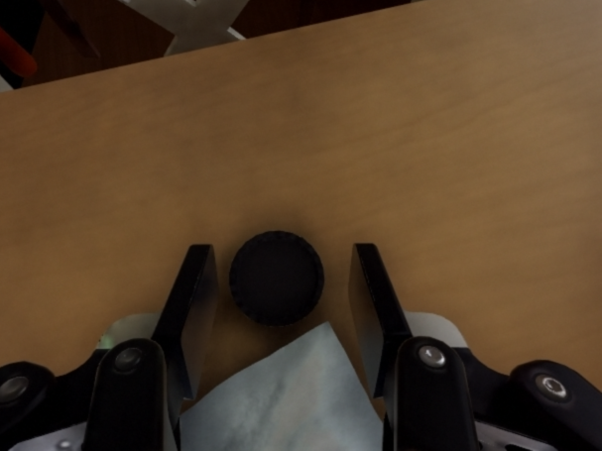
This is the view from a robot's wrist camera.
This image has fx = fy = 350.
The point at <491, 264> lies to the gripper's right.
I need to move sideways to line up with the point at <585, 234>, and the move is eleven centimetres to the right.
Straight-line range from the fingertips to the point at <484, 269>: seven centimetres.
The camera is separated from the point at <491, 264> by thirteen centimetres.
